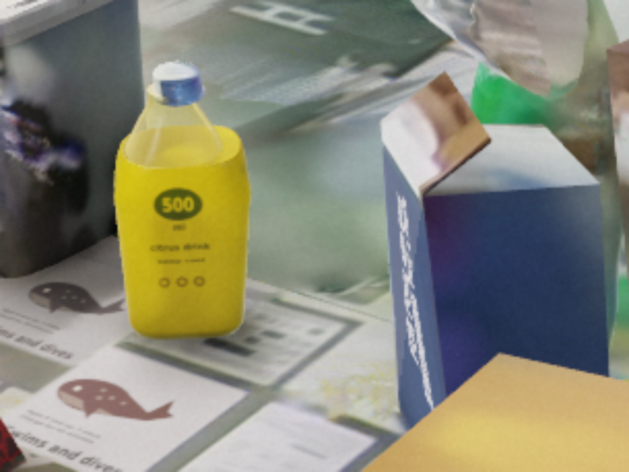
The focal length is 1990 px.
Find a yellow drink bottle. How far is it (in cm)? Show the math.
Location: (196, 252)
Opposite edges: (182, 105), (182, 338)
Apparent span = 338 − 105 = 233 px
Actual span ≈ 17.5 cm
Depth = focal length × actual span / apparent span = 1990 × 17.5 / 233 = 149.5 cm
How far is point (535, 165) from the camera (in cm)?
125.6
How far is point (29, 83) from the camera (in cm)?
147.9
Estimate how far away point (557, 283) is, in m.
1.251
